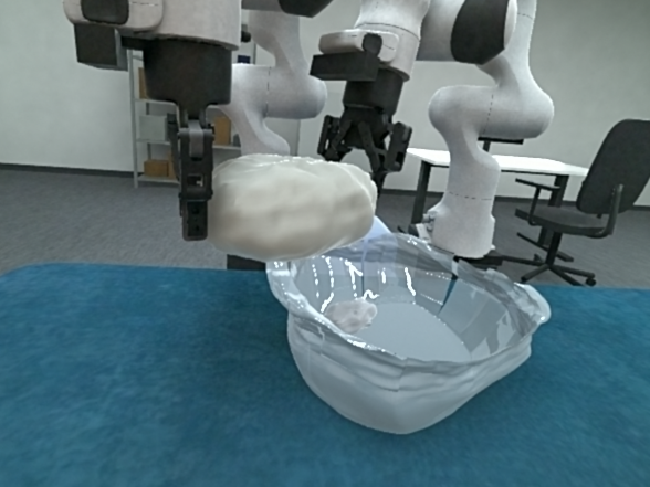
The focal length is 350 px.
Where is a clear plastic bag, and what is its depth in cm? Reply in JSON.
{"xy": [426, 377], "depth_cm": 32.7}
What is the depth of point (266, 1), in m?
0.358
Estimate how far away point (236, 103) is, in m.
0.745
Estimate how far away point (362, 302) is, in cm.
55.0
